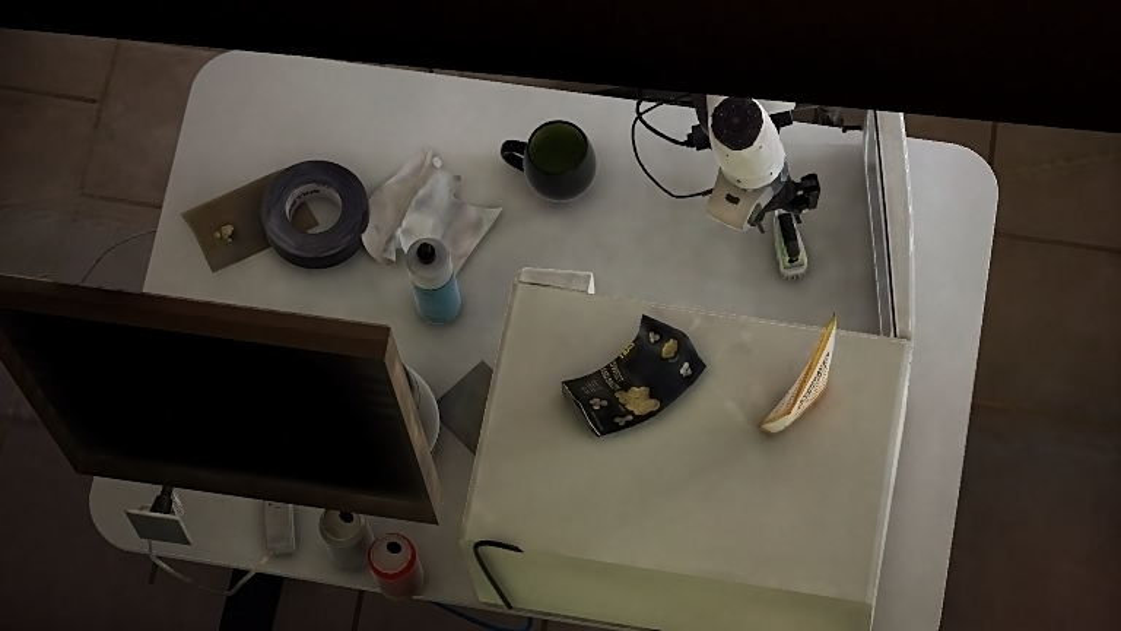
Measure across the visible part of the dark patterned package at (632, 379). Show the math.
True size ≈ 17.5 cm
Opposite edges: (582, 421), (685, 335)
Size in pixels = √((685 − 582)² + (421 − 335)²) = 134 px
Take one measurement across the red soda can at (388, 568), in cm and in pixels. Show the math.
True size ≈ 6.5 cm
Opposite edges: (373, 575), (418, 557)
Size in pixels = √((418 − 373)² + (575 − 557)²) = 48 px
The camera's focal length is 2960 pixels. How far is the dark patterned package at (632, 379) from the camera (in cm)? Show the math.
Depth = focal length × true size / size in pixels = 2960 × 17.5 / 134 = 386.6 cm
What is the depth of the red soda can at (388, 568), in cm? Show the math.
Depth = focal length × true size / size in pixels = 2960 × 6.5 / 48 = 400.8 cm
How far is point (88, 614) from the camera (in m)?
4.90
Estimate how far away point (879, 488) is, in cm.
378.5
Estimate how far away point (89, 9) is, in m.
2.42
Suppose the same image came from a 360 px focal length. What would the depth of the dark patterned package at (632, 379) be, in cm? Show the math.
Depth = focal length × true size / size in pixels = 360 × 17.5 / 134 = 47.0 cm
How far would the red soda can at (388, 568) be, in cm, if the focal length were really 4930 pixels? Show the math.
Depth = focal length × true size / size in pixels = 4930 × 6.5 / 48 = 667.6 cm
